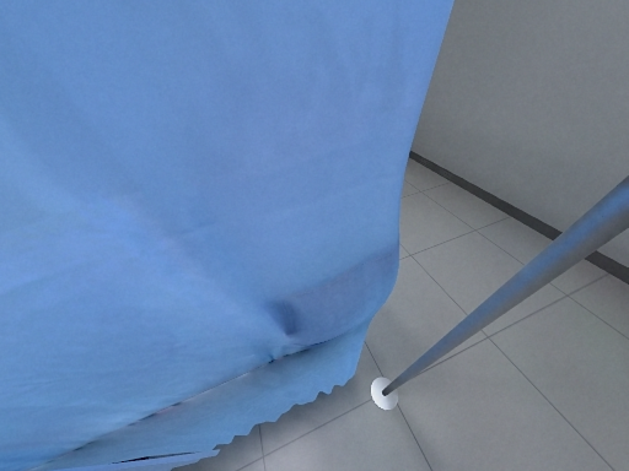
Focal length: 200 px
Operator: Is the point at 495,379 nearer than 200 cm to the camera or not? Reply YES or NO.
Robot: YES
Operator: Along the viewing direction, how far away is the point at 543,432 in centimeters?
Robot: 80.4 cm
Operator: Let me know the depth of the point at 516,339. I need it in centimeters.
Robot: 103.6 cm
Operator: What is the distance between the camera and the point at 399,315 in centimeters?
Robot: 116.4 cm
